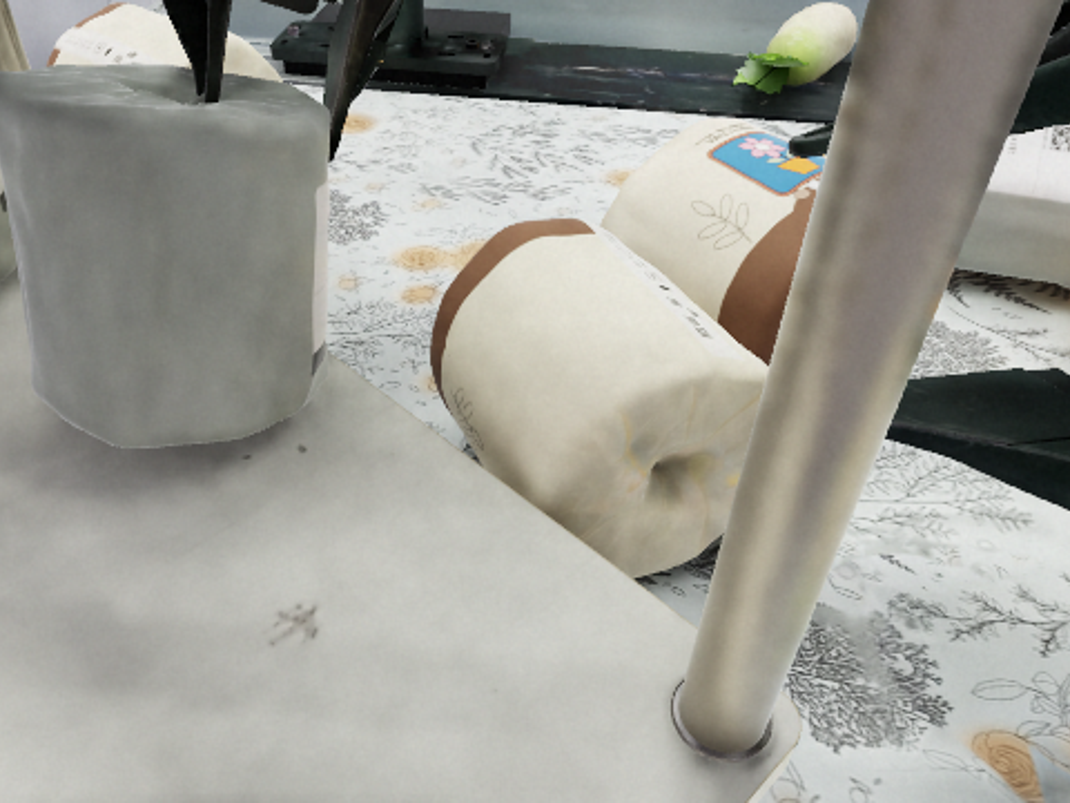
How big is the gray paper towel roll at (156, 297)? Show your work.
True size ≈ 13.7 cm
Endpoints: (156, 65), (156, 448)
Size in pixels = 448 − 65 = 383 px
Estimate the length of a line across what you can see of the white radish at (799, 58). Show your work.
True size ≈ 4.8 cm
Endpoints: (778, 33), (815, 77)
Size in pixels = √((815 − 778)² + (77 − 33)²) = 57 px
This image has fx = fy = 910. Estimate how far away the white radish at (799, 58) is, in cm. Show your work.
Depth = focal length × true size ÷ size in pixels = 910 × 4.8 ÷ 57 = 76.6 cm
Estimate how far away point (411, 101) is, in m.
0.743
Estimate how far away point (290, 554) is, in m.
0.309
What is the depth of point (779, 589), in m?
0.202
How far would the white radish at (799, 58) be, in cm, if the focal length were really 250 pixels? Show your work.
Depth = focal length × true size ÷ size in pixels = 250 × 4.8 ÷ 57 = 21.1 cm
